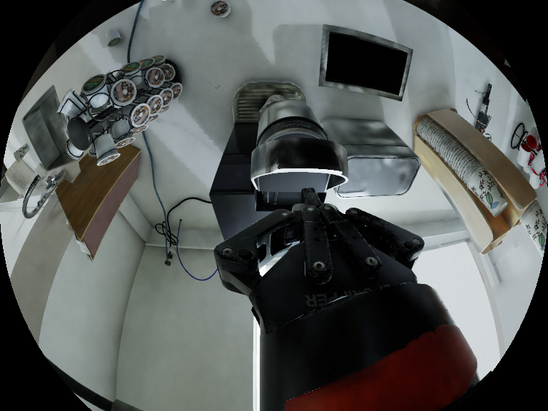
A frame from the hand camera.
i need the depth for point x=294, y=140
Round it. about 17 cm
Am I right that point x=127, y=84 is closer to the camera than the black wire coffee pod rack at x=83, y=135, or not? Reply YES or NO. NO
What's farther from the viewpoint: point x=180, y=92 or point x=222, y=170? point x=180, y=92
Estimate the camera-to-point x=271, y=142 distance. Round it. about 18 cm
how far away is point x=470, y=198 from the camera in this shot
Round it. about 30 cm
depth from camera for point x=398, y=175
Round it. about 41 cm
